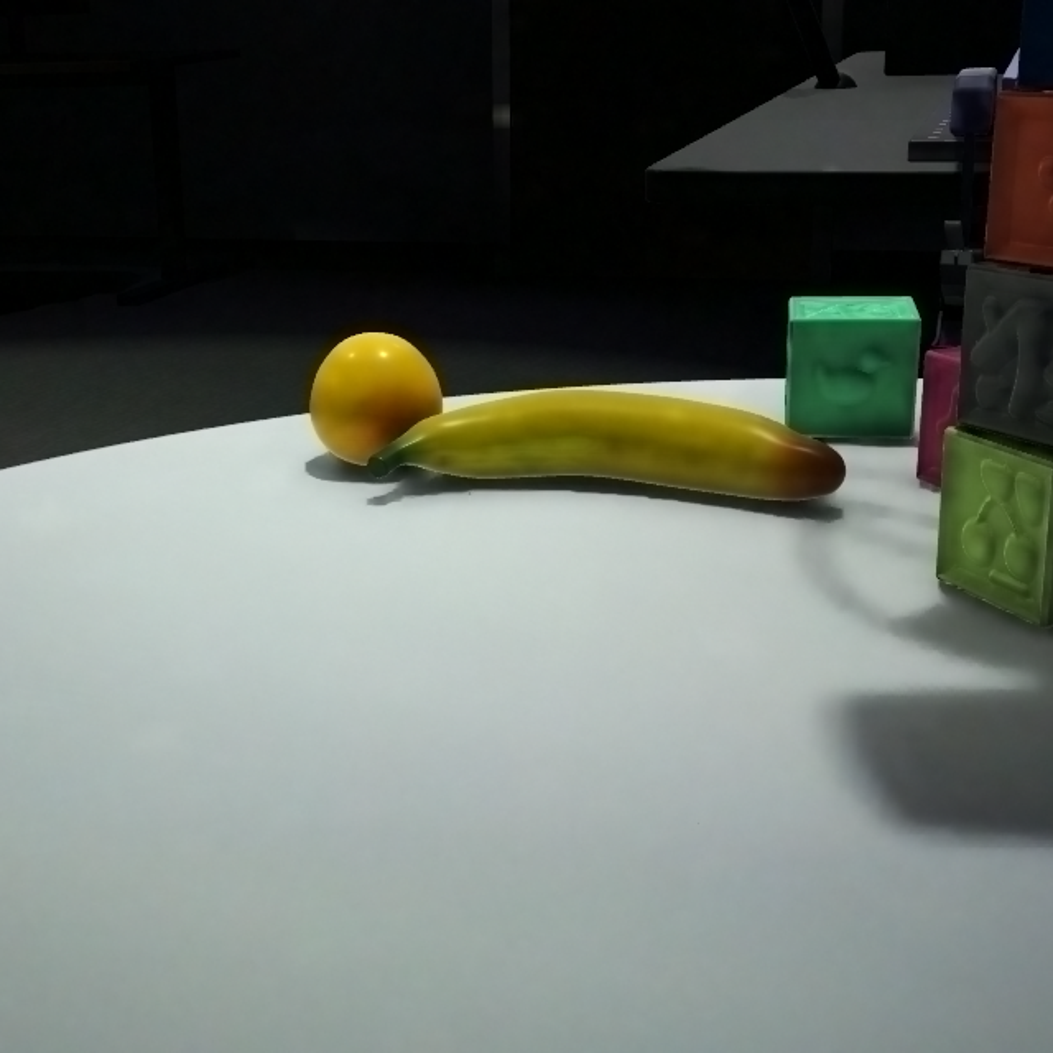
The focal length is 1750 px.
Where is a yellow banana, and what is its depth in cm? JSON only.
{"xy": [681, 453], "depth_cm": 69.4}
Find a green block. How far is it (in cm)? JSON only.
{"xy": [848, 397], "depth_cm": 76.4}
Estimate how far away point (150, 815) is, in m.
0.46
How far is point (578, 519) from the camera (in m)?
0.68
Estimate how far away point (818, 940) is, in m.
0.38
